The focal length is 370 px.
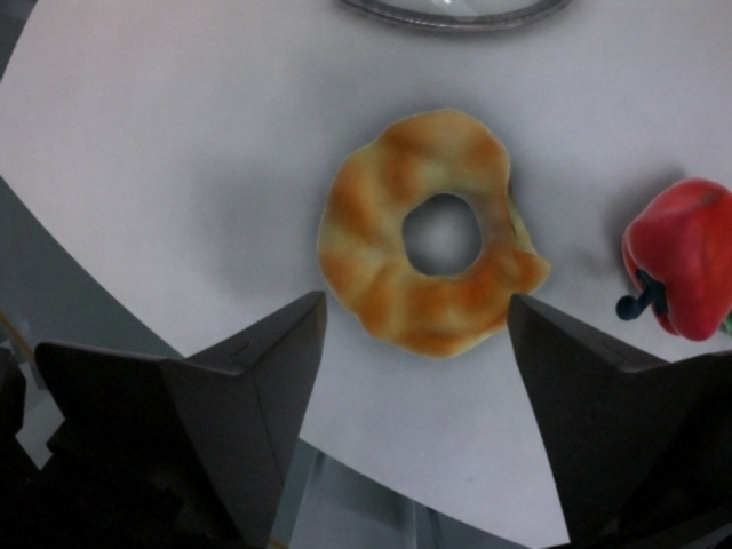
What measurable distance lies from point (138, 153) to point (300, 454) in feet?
3.935

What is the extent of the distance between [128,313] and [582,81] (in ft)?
4.253

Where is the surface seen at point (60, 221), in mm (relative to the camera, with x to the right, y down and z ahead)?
(-196, -34, 177)

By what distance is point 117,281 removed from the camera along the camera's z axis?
184mm

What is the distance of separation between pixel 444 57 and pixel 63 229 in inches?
9.48

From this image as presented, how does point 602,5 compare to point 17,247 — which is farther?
point 17,247

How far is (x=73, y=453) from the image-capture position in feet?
0.123

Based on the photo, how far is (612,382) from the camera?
56 mm

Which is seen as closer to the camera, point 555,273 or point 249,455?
point 249,455

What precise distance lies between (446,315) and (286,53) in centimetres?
13.8

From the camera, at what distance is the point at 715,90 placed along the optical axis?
0.127 meters

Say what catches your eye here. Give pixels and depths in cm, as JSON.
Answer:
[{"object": "donut", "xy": [435, 160], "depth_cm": 13.4}, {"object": "red bell pepper", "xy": [687, 237], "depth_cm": 10.3}]

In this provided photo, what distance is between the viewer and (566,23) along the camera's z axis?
13.1cm

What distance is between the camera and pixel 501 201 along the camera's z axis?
5.52 inches

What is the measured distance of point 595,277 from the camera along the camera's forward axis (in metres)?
0.164

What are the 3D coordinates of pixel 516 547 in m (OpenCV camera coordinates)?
(0.686, 1.244, 1.256)

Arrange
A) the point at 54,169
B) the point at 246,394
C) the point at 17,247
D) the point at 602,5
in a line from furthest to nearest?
the point at 17,247, the point at 54,169, the point at 602,5, the point at 246,394

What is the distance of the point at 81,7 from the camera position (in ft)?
0.452
